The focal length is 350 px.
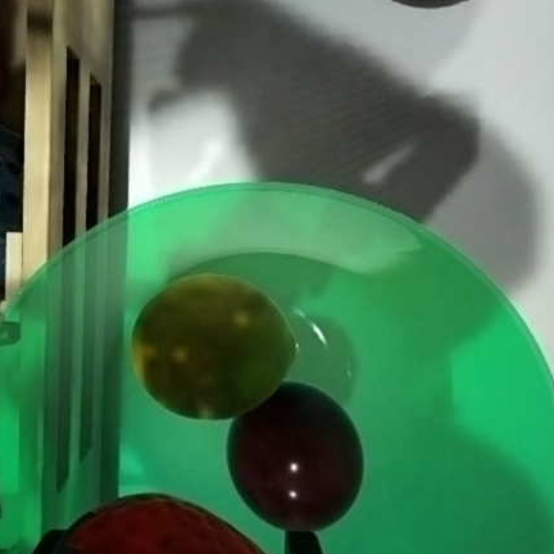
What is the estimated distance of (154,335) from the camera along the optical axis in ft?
0.375

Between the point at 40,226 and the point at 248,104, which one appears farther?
the point at 248,104

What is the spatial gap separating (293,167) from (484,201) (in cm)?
9.1

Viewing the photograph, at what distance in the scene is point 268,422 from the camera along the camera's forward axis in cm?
12.9

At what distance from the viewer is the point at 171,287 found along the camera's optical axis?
0.415 ft

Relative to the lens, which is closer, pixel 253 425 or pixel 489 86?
pixel 253 425

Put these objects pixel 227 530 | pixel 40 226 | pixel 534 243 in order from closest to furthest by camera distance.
pixel 227 530, pixel 40 226, pixel 534 243

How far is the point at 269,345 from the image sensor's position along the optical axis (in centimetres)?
12.1

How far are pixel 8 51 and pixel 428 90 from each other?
0.195 metres

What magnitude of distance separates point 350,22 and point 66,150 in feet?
0.459

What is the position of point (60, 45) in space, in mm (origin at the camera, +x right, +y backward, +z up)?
(-73, -105, 78)

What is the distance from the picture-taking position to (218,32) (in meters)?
0.156

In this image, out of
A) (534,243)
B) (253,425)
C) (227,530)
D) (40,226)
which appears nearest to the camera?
(227,530)

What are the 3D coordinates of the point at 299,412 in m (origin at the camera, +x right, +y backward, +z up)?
(0.006, -0.130, -0.049)

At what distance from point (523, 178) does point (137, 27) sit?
0.636 ft

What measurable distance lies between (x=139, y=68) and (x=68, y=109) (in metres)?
0.050

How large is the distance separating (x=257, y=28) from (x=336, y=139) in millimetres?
63

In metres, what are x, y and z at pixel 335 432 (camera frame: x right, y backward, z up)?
(0.019, -0.129, -0.054)

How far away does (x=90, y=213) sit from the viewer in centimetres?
14.2

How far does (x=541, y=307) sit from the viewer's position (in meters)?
0.185

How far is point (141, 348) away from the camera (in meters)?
0.116

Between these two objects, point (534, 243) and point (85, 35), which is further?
point (534, 243)

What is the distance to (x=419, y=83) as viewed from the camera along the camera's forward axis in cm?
16.9
